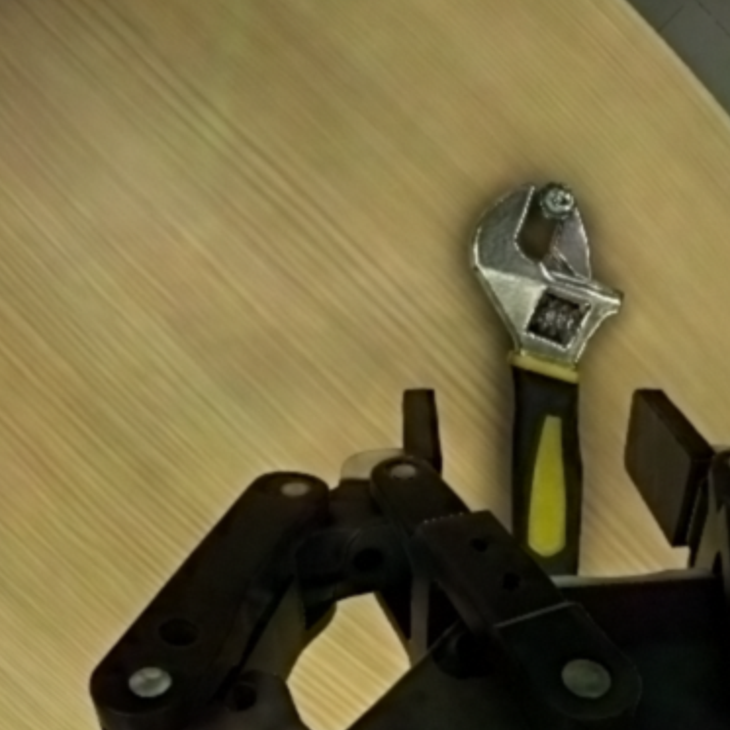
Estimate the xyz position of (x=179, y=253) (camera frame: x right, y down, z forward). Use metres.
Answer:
(-0.069, -0.041, 0.257)

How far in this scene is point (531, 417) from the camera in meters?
0.247

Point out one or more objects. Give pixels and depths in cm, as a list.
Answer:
- shifting spanner [543, 392]: 24.5 cm

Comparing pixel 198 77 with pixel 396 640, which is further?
pixel 396 640

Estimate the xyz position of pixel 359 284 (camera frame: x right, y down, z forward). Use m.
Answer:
(-0.002, -0.029, 0.257)

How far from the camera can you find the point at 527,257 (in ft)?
0.787

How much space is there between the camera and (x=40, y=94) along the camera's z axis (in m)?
0.248

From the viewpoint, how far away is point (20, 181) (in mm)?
255

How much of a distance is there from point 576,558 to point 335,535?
17.1 cm

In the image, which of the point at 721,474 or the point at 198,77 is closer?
the point at 721,474

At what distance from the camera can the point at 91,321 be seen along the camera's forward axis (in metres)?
0.263

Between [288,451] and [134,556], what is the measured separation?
0.272 ft

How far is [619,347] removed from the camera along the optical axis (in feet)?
0.841

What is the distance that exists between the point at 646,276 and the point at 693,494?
14.1 cm

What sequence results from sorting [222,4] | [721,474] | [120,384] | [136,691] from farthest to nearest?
[120,384] → [222,4] → [721,474] → [136,691]

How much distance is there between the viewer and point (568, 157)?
245mm

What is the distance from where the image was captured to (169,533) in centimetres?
27.7

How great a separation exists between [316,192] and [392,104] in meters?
0.042
